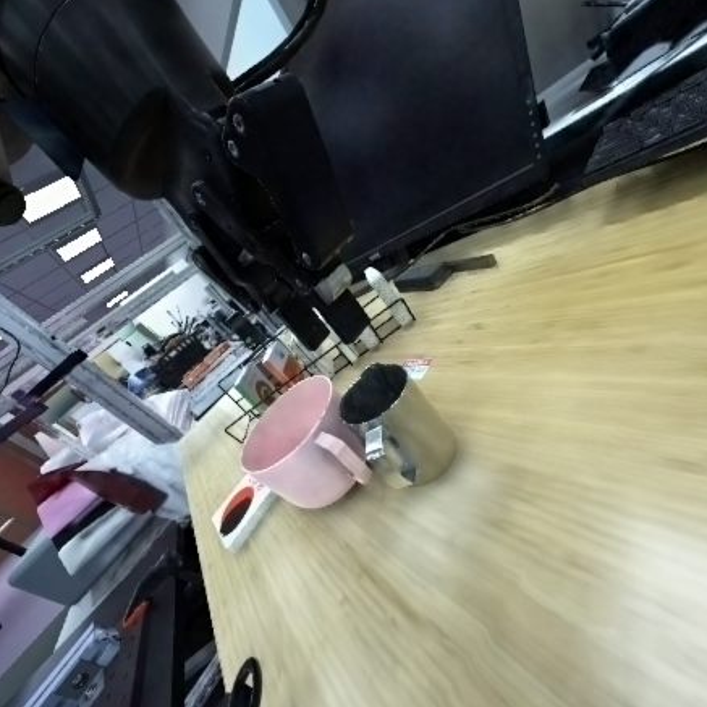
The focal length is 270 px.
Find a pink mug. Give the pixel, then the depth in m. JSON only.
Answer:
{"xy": [306, 445], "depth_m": 0.222}

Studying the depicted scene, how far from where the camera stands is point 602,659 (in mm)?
118

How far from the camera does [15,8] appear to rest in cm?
8.9

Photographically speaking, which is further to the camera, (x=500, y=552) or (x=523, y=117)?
(x=523, y=117)

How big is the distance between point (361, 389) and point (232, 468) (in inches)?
13.69

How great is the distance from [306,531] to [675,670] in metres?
0.238

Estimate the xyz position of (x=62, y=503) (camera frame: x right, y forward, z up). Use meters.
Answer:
(-0.926, 0.746, -0.482)

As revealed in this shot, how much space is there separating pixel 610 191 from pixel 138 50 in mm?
551

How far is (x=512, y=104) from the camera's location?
16.15 inches

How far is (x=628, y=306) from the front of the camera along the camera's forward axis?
25.9 cm

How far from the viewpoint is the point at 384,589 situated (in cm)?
18.2

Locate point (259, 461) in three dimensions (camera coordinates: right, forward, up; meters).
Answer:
(-0.110, 0.289, -0.126)

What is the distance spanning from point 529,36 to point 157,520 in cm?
247.0

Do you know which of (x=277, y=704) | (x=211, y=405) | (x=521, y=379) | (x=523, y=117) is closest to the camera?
(x=277, y=704)

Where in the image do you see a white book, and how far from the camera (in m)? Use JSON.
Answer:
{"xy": [245, 495], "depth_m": 0.343}

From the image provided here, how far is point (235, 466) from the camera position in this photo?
454mm

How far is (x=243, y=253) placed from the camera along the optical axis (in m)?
0.151

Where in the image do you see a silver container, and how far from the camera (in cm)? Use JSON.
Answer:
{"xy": [390, 444], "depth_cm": 20.7}

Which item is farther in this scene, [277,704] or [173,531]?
[173,531]

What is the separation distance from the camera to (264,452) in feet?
0.999
